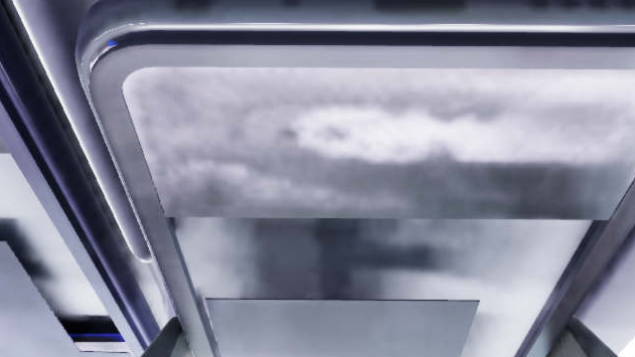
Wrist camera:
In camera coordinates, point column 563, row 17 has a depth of six centimetres.
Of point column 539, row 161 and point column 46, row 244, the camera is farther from point column 46, row 244.
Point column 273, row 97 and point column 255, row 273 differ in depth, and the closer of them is point column 273, row 97.
